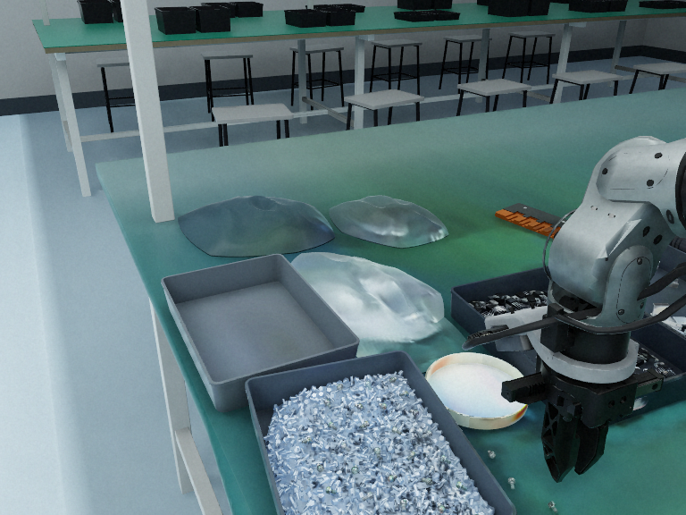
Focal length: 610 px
Who is nearer to the camera, the empty tray at pixel (246, 339) or the plastic bag at pixel (278, 224)?
A) the plastic bag B) the empty tray
B) the empty tray

Tell me the distance between the camera and the spot at (67, 464).
A) 147.4 cm B) 76.2 cm
A) 147.4 cm

So how far away from us is the dark screw tray at pixel (264, 389) in this picture?
A) 88.4 cm B) 55.0 cm
B) 55.0 cm

Need depth of the clear bag at pixel (393, 220) from the camera.
A) 41.4 cm B) 89.7 cm
B) 89.7 cm

Say whether the spot at (631, 191) is located less than 80 cm from the camera that shot this.
A) No B) Yes
B) Yes

If I'm looking through this camera, how far away is the spot at (181, 165)?
A) 16.4 cm B) 118.8 cm C) 61.4 cm D) 31.7 cm
B) 118.8 cm

Does the spot at (300, 494) or the spot at (577, 164) sit farther from the camera?
A) the spot at (300, 494) B) the spot at (577, 164)
B) the spot at (577, 164)

The spot at (486, 197) or the spot at (270, 211): which one is nearer the camera?
A) the spot at (486, 197) B) the spot at (270, 211)
B) the spot at (270, 211)

